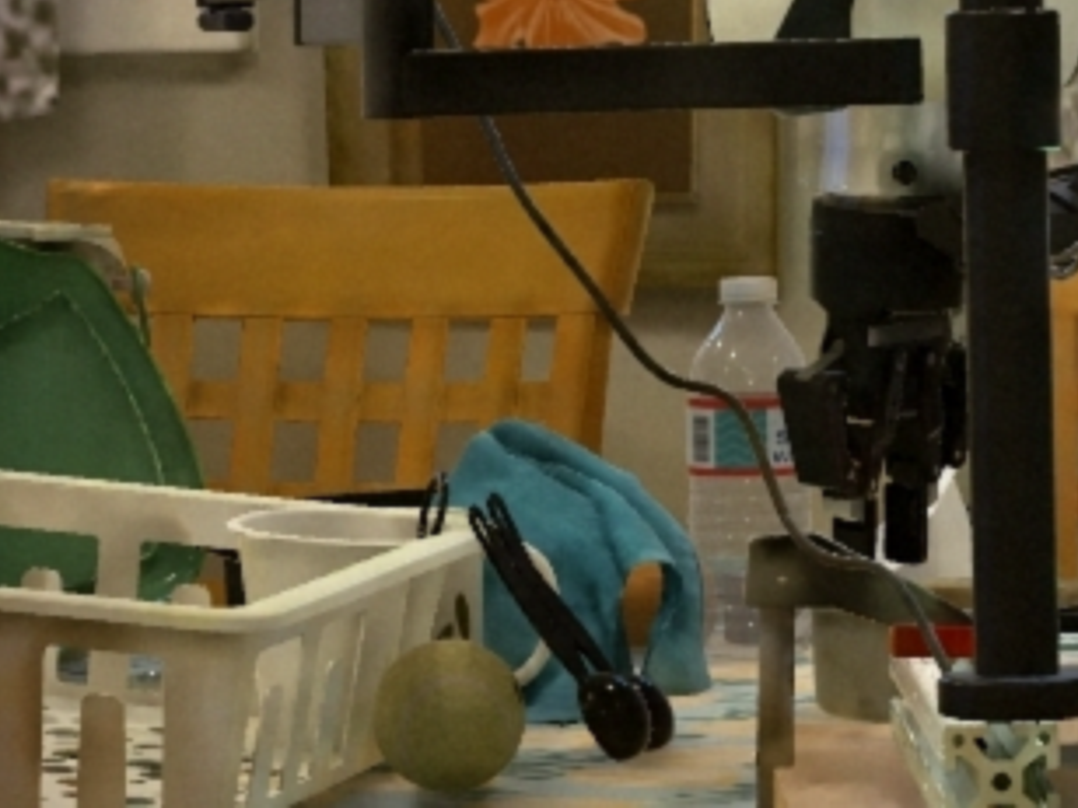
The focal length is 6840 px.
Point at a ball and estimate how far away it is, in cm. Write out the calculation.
Pixel: (456, 697)
Edge pixels: (371, 717), (525, 717)
Apparent size = 525 - 371 = 154 px
Actual size ≈ 6.7 cm
Distance = focal length · actual size / apparent size = 6840 · 6.7 / 154 = 297.6 cm
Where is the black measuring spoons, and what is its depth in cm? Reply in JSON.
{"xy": [617, 725], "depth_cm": 310.6}
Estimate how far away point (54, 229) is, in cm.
349.0
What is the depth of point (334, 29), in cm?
250.1
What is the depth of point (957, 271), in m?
3.151
